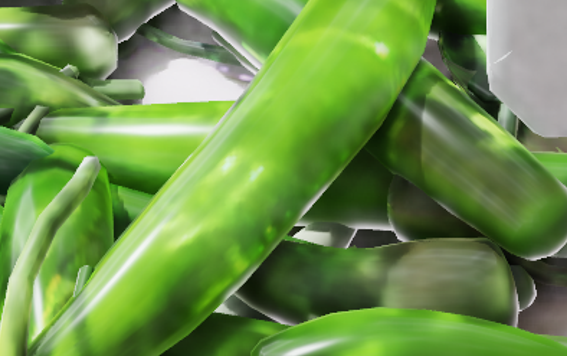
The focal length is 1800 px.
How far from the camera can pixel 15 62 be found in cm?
42.7

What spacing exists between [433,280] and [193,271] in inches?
2.17

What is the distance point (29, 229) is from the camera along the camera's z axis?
369 mm

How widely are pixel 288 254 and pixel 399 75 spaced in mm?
45

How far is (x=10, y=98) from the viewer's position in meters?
0.422

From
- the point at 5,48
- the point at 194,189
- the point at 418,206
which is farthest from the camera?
the point at 5,48

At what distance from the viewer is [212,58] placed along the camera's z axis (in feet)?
1.467

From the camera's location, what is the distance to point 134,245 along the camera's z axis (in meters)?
0.351

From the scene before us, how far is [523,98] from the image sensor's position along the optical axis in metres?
0.288

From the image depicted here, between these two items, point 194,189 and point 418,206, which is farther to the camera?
point 418,206

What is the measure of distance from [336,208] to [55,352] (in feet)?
0.275

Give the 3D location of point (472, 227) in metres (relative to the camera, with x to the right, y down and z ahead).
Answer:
(0.041, 0.010, 0.385)

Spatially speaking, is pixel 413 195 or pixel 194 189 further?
pixel 413 195

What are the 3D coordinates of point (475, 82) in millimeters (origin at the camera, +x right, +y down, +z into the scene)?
(43, -21, 406)

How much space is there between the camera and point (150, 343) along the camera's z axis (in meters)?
0.349

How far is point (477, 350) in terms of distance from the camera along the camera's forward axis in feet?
1.132

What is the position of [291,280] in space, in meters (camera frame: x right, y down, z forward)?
(0.002, 0.022, 0.380)

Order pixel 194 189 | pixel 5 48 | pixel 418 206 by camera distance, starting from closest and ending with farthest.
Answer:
pixel 194 189 < pixel 418 206 < pixel 5 48

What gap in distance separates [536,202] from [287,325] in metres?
0.058

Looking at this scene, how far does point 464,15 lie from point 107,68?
90 mm

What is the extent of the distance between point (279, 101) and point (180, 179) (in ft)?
0.087

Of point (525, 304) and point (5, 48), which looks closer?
point (525, 304)

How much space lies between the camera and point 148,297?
347 mm
